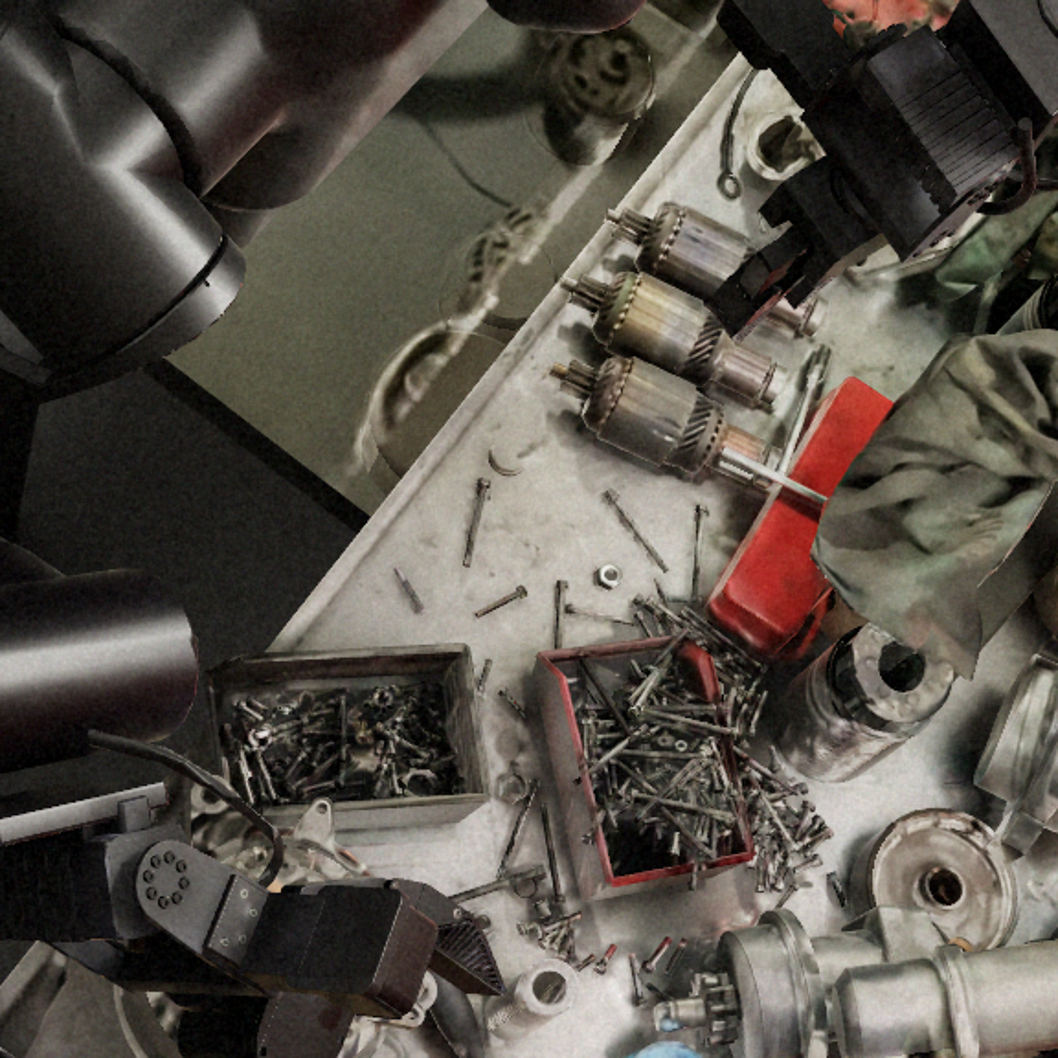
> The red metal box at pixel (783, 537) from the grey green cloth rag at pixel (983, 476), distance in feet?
0.5
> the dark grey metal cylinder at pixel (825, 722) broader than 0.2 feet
Yep.
